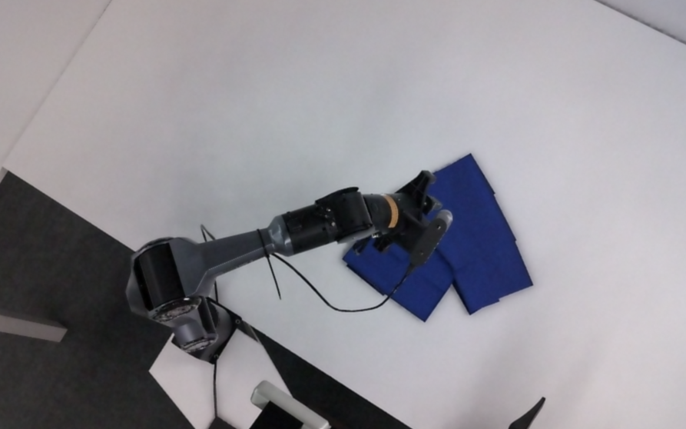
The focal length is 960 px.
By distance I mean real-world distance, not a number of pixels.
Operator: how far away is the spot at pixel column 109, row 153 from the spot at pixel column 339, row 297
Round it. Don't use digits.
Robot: fifty-one centimetres
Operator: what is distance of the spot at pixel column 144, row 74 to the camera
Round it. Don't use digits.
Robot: one hundred seventy-nine centimetres
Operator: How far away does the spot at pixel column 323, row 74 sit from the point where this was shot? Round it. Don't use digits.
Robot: one hundred seventy-three centimetres
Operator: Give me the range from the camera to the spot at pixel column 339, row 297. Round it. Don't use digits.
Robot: one hundred sixty-four centimetres
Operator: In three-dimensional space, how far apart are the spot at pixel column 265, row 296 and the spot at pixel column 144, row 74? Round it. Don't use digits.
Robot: forty-eight centimetres
